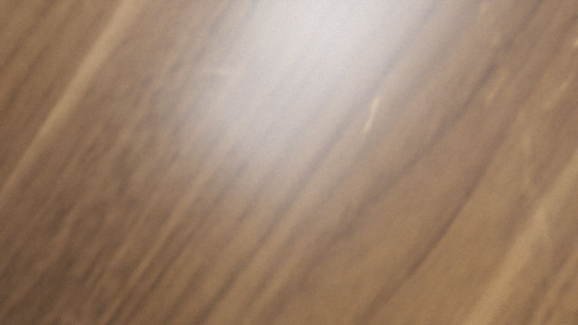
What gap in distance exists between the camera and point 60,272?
0.377ft

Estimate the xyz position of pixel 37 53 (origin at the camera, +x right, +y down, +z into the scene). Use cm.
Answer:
(-5.9, -2.6, 11.6)

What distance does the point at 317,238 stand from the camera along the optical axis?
11.4cm

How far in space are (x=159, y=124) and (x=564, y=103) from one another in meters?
0.093

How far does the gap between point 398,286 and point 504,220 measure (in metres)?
0.028

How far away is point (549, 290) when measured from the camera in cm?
11.2

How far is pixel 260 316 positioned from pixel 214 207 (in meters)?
0.027

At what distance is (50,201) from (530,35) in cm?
11.7

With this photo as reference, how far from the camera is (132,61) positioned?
116mm

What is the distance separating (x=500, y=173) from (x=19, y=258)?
0.370ft

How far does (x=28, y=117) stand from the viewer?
0.380 ft

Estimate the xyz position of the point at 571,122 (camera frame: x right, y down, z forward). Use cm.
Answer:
(6.5, -0.9, 11.3)

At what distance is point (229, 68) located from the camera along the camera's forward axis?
115 millimetres

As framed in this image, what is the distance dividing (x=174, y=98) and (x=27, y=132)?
35 millimetres

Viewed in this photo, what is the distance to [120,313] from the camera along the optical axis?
0.114m

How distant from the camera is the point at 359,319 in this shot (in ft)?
0.371

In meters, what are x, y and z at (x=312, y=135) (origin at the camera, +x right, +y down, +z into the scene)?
(0.005, -0.006, 0.114)

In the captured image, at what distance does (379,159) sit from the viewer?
0.114 meters
